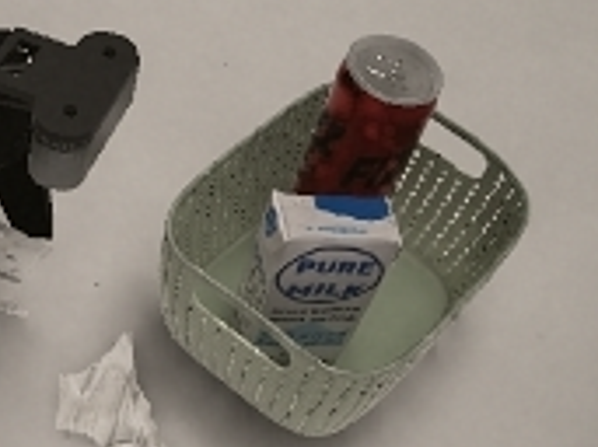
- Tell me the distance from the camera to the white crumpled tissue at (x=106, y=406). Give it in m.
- 0.613 m
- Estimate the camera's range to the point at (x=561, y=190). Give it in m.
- 0.850 m
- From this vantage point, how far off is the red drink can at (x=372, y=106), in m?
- 0.630 m
